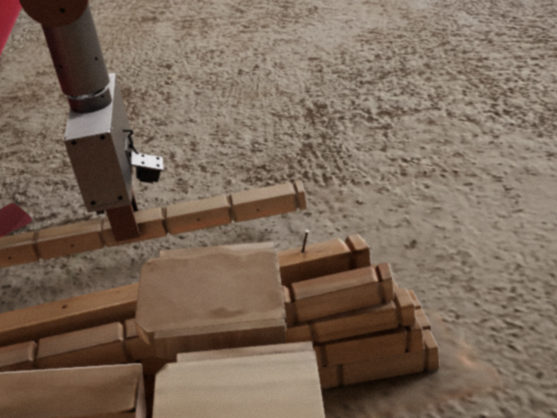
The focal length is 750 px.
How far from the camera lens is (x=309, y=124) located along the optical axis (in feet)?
3.575

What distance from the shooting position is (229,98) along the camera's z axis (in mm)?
1206

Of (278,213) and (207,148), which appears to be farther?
(207,148)

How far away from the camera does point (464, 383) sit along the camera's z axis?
2.129 feet

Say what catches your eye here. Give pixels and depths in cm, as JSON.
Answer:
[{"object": "stacked bar", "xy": [364, 318], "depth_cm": 62.9}]

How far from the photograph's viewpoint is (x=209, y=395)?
44.0cm

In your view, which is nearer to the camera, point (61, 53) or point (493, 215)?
point (61, 53)

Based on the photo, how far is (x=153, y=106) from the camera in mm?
1222

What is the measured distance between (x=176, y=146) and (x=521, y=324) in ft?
1.895

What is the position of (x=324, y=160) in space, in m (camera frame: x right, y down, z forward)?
(0.061, -0.064, 0.998)

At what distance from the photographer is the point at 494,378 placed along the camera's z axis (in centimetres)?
64.9

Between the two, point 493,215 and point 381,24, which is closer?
point 493,215

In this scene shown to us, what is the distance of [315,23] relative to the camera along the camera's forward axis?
1433 mm

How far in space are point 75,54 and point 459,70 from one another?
664 millimetres

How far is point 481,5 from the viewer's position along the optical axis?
1.389 metres

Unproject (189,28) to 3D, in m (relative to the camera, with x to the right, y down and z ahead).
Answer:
(-0.179, -0.364, 1.513)

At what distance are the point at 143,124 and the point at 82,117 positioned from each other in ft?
1.413

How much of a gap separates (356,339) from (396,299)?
0.156 ft
